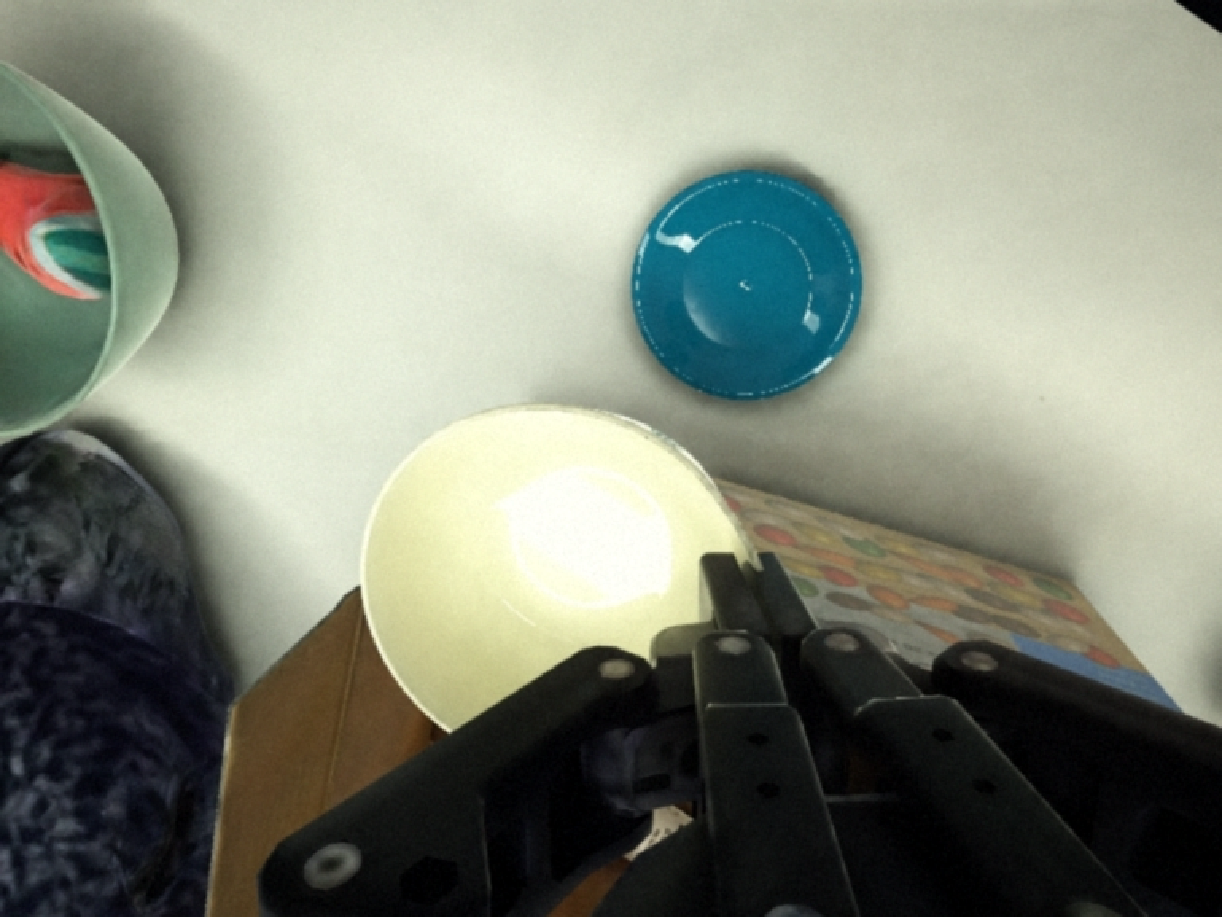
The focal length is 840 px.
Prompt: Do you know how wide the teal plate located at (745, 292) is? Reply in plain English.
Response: That'd be about 9.9cm.

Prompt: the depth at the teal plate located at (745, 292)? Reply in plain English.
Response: Looks like 37.4cm.

